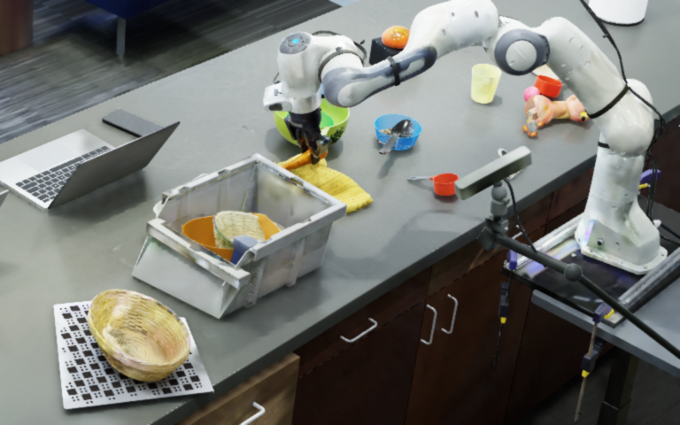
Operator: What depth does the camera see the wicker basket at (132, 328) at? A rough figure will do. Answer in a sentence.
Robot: The camera sees the wicker basket at (132, 328) at a depth of 11 feet.
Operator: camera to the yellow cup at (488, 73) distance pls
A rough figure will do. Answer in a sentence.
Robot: Looking through the camera, the yellow cup at (488, 73) is about 14 feet away.
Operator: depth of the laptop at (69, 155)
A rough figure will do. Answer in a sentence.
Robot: The laptop at (69, 155) appears at a camera distance of 13 feet.
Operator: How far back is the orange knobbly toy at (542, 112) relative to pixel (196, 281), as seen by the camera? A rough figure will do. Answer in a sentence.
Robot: The orange knobbly toy at (542, 112) sits deeper in the scene than pixel (196, 281), by 3 feet.
